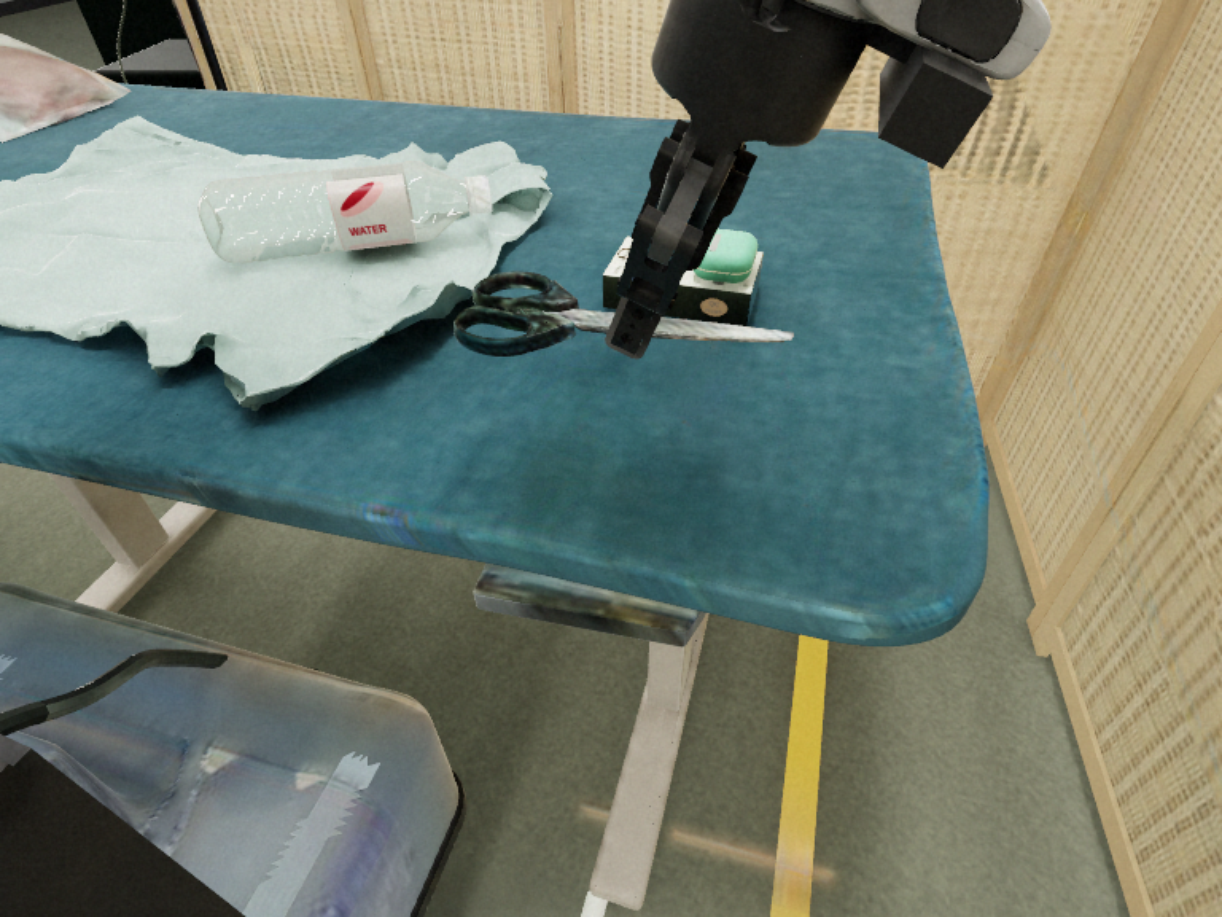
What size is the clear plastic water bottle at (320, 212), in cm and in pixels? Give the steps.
Real size ≈ 20.9 cm
Edge pixels: (202, 224), (470, 198)
Size in the image = sqrt((470 - 202)^2 + (224 - 198)^2) = 269 px
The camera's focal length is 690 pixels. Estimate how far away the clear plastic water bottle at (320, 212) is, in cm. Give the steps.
Distance from the camera = focal length * real size / size in the image = 690 * 20.9 / 269 = 53.6 cm
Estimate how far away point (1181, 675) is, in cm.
80.9
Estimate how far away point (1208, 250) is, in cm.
85.0
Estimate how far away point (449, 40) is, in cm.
138.6
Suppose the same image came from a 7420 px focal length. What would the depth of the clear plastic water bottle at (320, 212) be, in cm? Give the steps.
Distance from the camera = focal length * real size / size in the image = 7420 * 20.9 / 269 = 576.5 cm
